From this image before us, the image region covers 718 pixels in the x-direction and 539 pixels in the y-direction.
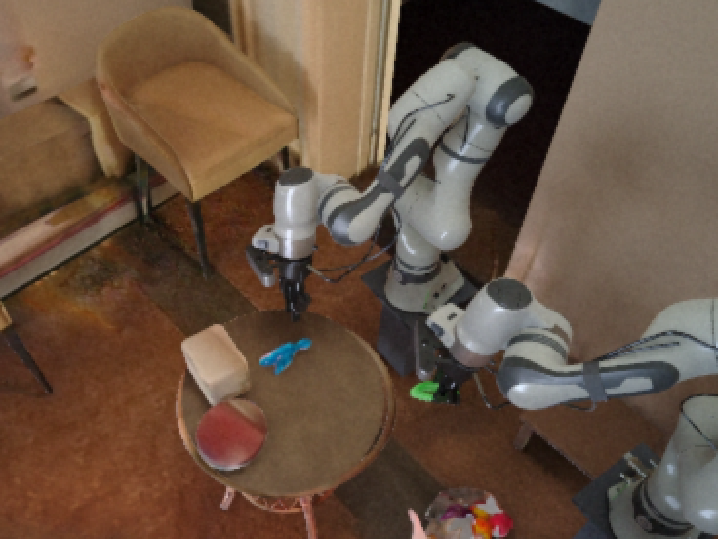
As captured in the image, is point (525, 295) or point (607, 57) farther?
point (607, 57)

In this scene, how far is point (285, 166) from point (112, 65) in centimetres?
66.7

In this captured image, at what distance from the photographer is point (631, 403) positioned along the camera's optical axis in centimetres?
199.8

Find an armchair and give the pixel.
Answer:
[194,106]

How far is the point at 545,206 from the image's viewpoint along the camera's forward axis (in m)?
1.818

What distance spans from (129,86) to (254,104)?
1.427 feet

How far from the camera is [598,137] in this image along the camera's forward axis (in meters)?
1.591

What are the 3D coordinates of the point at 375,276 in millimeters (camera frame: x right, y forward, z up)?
(43, 1972, -19)

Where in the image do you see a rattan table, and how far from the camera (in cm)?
(330,442), 148.1 cm

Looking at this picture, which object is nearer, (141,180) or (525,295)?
(525,295)

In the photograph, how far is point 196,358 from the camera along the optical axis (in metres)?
1.440

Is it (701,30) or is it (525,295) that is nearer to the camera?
(525,295)

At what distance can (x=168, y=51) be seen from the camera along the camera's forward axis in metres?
2.269

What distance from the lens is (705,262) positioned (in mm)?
1576

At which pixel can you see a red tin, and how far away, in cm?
(239, 438), 141.6 cm

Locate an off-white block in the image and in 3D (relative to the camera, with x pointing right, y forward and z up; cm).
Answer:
(225, 362), at (-28.5, 143.7, -19.7)

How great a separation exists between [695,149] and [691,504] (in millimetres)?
675

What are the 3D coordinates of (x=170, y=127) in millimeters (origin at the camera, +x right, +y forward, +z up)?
(-593, 2104, 445)

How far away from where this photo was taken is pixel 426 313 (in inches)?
74.27

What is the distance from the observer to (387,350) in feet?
7.195

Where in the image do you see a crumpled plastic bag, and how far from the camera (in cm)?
(451, 532), 185.1 cm

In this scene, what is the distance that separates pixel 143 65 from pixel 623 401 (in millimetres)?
1799
